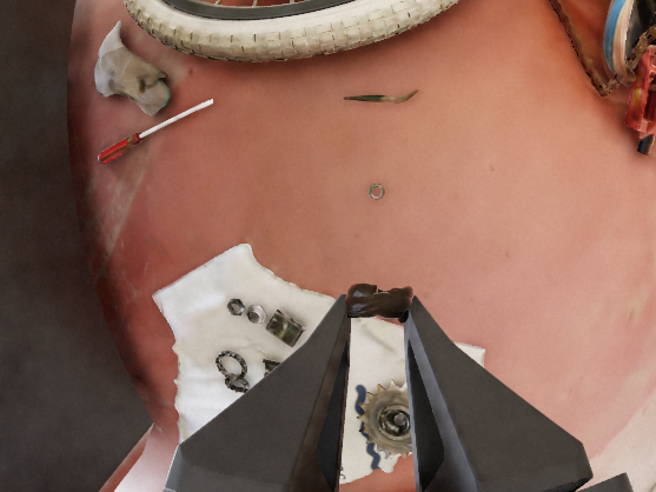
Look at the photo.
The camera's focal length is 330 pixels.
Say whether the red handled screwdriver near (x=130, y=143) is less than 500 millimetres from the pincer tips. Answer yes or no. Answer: Yes.
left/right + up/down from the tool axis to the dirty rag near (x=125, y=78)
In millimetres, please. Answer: Left by 214 millimetres, then up by 83 millimetres.
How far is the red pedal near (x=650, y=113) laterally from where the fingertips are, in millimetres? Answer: Right by 259 millimetres.
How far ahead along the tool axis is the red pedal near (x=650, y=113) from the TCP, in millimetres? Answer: Around 158 millimetres.
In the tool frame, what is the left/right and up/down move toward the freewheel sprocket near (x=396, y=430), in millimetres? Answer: Right by 17 millimetres, then down by 211 millimetres.
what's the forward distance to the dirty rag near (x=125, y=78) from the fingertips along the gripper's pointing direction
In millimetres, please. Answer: Around 154 millimetres.
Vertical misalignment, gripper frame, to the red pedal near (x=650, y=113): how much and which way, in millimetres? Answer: Up by 56 millimetres.
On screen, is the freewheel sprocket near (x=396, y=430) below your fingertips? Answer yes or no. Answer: Yes.
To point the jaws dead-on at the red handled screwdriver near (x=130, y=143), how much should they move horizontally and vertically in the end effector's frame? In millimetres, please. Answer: Left by 223 millimetres, then up by 24 millimetres.
